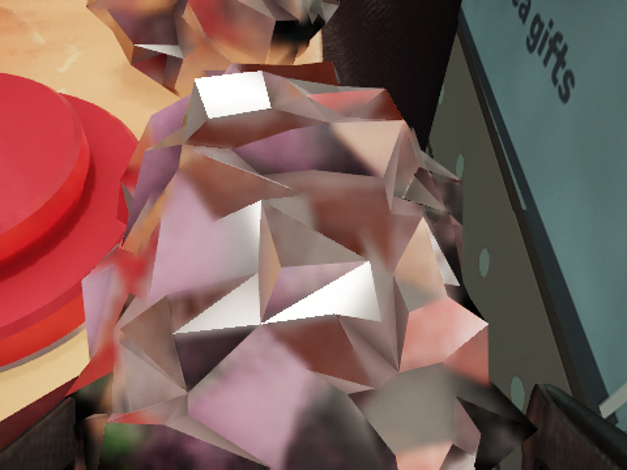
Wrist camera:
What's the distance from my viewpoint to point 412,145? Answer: 10.2cm
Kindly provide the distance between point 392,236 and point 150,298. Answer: 3.7cm
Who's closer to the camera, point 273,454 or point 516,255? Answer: Point 273,454
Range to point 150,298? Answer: 8.2cm
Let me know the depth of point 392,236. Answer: 8.5cm
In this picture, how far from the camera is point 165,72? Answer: 19.6cm
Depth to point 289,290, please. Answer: 7.5cm
